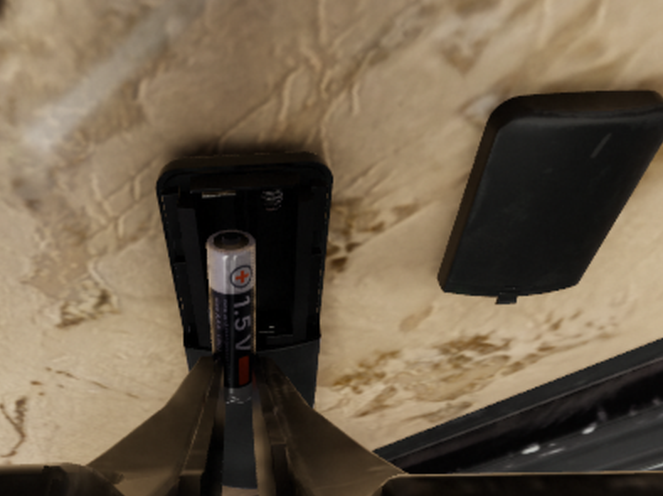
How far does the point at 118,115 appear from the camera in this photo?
11.9 centimetres

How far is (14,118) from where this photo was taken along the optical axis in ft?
0.38

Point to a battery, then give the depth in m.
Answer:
(234,249), 0.121 m

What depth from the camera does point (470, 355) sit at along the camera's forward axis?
202mm

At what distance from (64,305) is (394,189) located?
0.09 m

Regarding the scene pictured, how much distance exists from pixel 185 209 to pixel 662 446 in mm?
239

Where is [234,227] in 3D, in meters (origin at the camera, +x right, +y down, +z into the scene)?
(-0.023, -0.005, 0.140)

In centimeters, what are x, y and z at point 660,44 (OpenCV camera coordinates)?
(6.3, -3.9, 12.8)

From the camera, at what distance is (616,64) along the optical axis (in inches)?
5.12

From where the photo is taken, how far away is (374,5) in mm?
113

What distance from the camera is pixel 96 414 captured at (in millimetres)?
200

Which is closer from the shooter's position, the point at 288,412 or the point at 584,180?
the point at 288,412

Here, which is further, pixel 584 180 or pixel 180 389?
pixel 584 180

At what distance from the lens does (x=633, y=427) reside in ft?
0.81

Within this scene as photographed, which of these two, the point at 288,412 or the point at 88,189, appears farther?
the point at 88,189

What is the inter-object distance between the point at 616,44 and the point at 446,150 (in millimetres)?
37

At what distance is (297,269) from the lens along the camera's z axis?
14.1cm

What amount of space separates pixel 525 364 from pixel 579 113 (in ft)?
0.35
